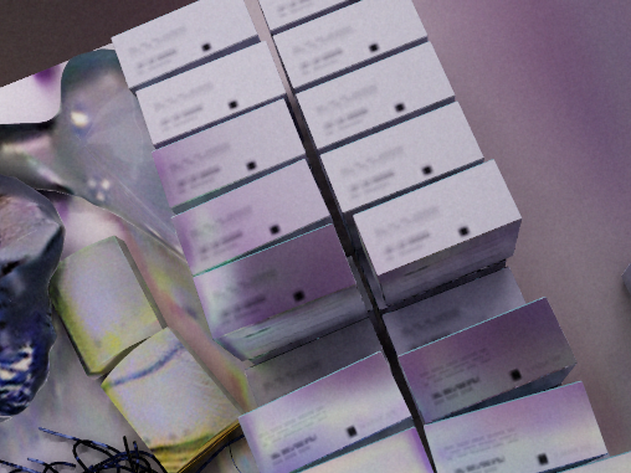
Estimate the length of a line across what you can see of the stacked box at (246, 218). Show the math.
Physical size: about 10.1 cm
Opposite edges: (180, 244), (319, 191)
Size in pixels = sqrt((319 - 180)^2 + (244 - 191)^2) = 149 px
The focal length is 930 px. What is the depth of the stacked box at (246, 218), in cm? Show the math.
Distance = focal length * physical size / size in pixels = 930 * 10.1 / 149 = 63.0 cm
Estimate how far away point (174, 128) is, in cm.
65.8
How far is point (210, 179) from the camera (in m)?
0.643
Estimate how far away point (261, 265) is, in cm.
62.0
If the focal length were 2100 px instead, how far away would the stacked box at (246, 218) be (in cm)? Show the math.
Distance = focal length * physical size / size in pixels = 2100 * 10.1 / 149 = 142.3 cm
